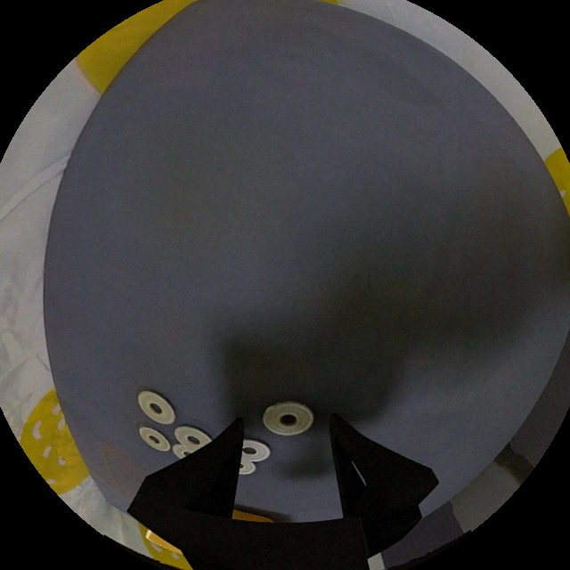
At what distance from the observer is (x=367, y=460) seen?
56 millimetres

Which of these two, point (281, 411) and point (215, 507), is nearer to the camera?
point (215, 507)

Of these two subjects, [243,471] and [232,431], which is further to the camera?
[243,471]

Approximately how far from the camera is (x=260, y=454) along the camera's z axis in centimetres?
12.3

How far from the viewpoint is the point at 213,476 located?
0.06 meters

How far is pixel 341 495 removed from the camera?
0.07 meters

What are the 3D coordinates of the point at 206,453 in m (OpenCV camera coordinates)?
(-0.033, 0.070, 0.065)

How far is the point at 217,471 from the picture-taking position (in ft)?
0.20

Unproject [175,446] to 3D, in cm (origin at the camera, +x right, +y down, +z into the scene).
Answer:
(-9.1, 13.4, 12.5)

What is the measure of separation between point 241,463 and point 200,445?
3.6 centimetres

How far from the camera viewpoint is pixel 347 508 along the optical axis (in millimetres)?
60

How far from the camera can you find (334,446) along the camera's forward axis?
94 millimetres

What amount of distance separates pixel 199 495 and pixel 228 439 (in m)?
0.04

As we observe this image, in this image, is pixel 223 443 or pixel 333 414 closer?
pixel 223 443

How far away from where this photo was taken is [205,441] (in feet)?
0.40

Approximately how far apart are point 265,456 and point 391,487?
119 millimetres

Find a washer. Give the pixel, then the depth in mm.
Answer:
(276, 410), 115 mm
